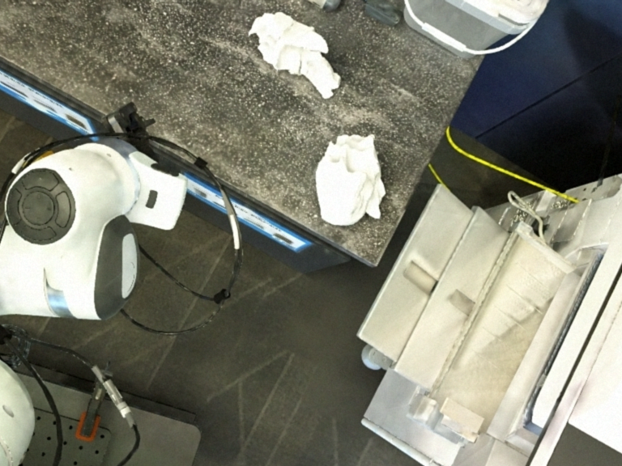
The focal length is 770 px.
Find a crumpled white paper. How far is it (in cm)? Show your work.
Pixel: (302, 42)
Opposite edges: (252, 24), (336, 73)
Size in pixels = sqrt((336 - 252)**2 + (73 - 24)**2) = 97 px
Actual size ~ 15.8 cm
Distance from the camera = focal length * actual size / size in pixels = 770 * 15.8 / 97 = 125.4 cm
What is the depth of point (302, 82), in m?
1.307
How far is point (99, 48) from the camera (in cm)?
124.1
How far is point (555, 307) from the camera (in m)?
1.459
